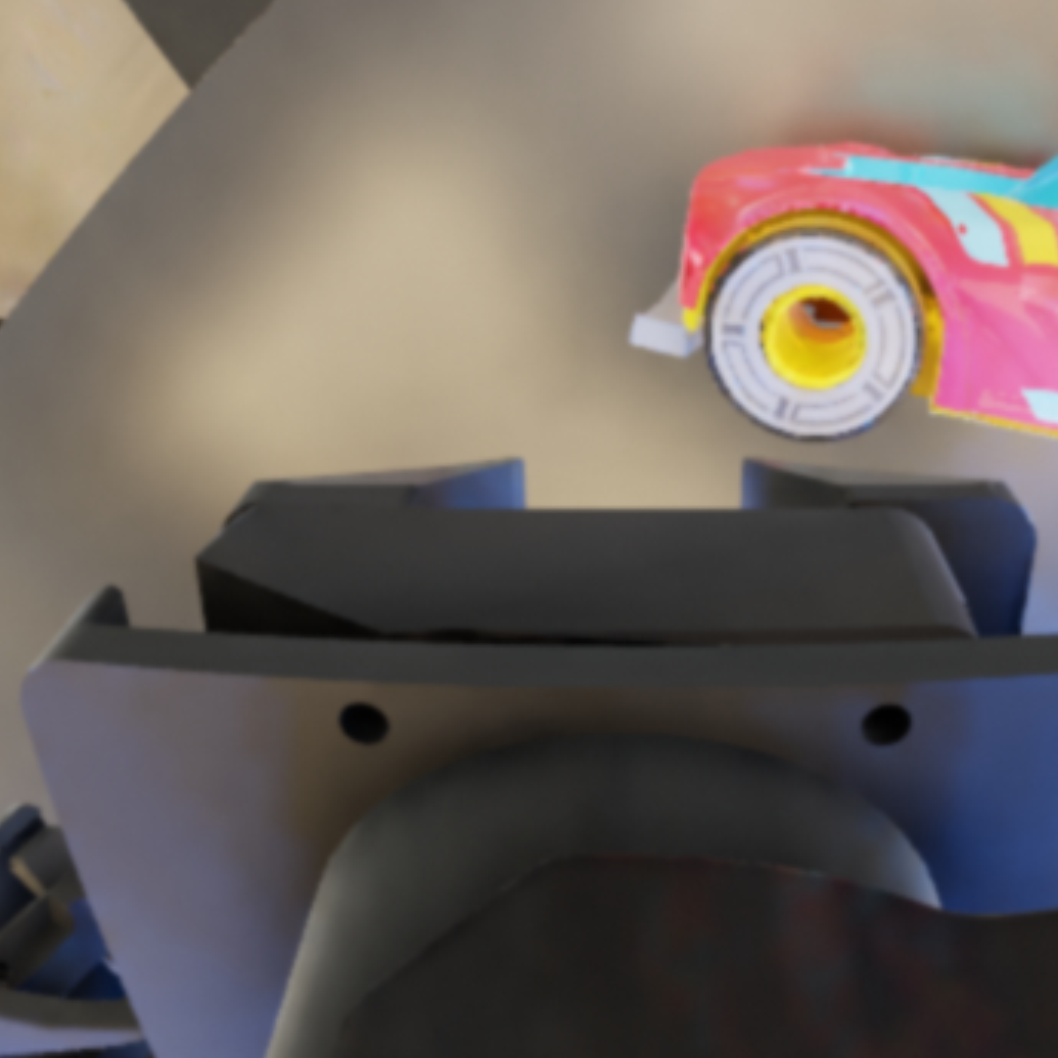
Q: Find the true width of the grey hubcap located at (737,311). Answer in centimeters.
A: 3.8
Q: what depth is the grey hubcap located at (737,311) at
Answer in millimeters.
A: 215
